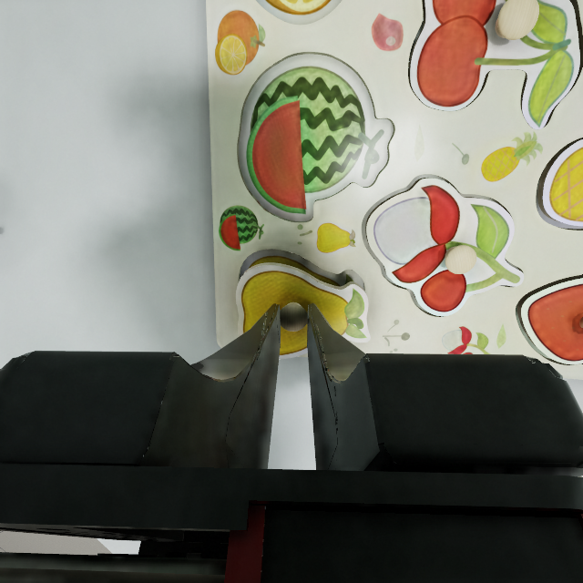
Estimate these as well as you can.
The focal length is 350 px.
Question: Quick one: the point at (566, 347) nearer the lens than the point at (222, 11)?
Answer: No

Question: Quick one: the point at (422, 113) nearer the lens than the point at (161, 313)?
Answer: Yes

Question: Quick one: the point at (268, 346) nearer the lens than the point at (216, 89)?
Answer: Yes

